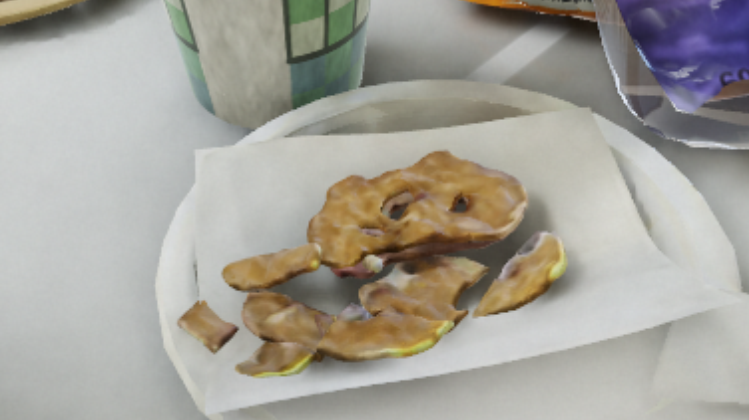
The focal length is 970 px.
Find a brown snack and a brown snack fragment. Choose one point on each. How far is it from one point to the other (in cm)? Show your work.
Brown snack: at (339, 225), depth ≈ 26.3 cm
Brown snack fragment: at (425, 293), depth ≈ 24.9 cm
Offset across the image ≈ 2.9 cm
Depth offset = 26.3 − 24.9 = 1.4 cm
Distance = √(offset across the image² + depth offset²) = √(2.9² + 1.4²) = 3.2 cm
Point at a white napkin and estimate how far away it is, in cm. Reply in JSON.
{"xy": [548, 411], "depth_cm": 22.8}
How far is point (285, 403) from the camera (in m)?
0.231
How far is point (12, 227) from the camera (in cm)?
29.2
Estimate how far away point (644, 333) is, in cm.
24.3
